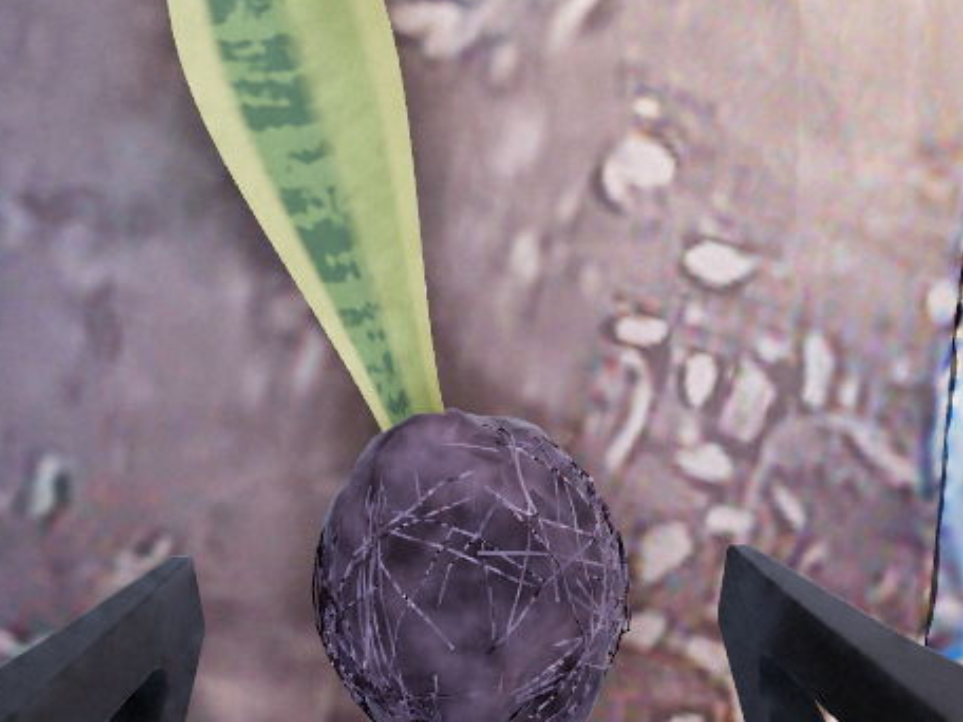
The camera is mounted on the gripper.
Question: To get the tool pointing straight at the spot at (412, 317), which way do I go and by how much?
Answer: Left: 0.3 inches and up: 1.3 inches.

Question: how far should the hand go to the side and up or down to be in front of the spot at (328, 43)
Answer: Left: 0.9 inches and up: 2.8 inches.

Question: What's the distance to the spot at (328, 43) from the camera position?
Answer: 5.3 inches.

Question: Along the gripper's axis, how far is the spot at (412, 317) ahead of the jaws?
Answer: 1.0 inches.

